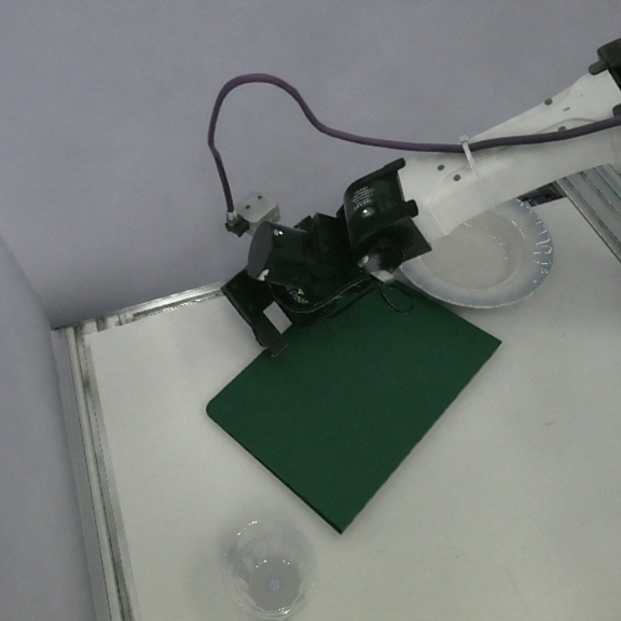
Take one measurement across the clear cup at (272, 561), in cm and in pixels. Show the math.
True size: about 8.4 cm
Endpoints: (248, 612), (292, 523)
Size in pixels = sqrt((292 - 248)^2 + (612 - 523)^2) = 99 px
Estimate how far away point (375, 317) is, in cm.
79.8
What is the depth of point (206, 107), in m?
0.678
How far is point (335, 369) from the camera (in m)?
0.757
